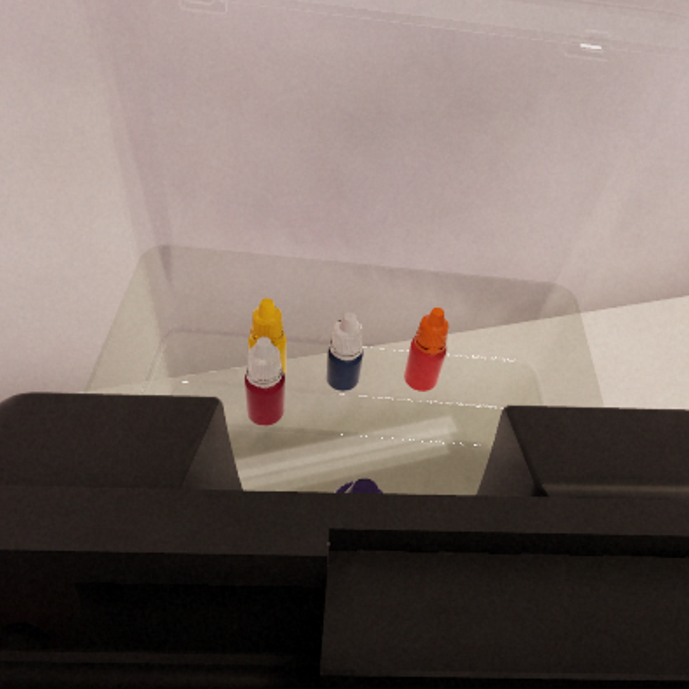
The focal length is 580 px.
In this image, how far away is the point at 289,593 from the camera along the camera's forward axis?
0.043 metres

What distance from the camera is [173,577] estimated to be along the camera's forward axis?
0.128ft

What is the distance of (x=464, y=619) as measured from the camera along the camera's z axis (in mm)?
35

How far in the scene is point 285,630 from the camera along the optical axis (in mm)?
45

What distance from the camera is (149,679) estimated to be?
0.039 m

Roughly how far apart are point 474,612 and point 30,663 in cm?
2.8

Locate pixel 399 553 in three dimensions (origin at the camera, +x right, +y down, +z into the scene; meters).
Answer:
(0.004, 0.013, 0.039)

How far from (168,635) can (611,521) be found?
33 millimetres

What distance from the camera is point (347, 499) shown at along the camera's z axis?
1.61 inches

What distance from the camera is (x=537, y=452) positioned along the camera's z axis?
46mm

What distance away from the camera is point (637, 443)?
47 millimetres

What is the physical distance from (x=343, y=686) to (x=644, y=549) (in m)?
0.021

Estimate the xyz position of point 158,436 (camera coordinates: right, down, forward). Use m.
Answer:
(-0.014, 0.007, 0.047)
